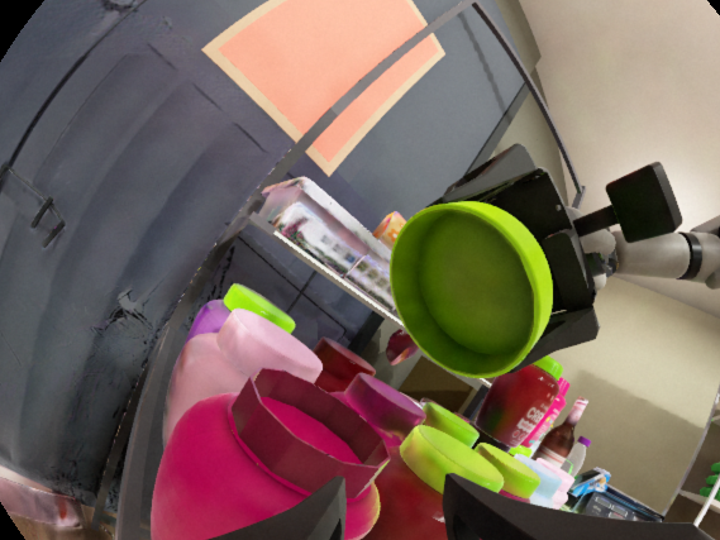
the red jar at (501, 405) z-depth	370 mm
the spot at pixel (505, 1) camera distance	811 mm
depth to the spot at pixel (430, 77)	698 mm
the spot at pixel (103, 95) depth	313 mm
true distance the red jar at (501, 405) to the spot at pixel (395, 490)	287 mm
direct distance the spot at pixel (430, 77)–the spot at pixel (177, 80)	632 mm
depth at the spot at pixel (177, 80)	386 mm
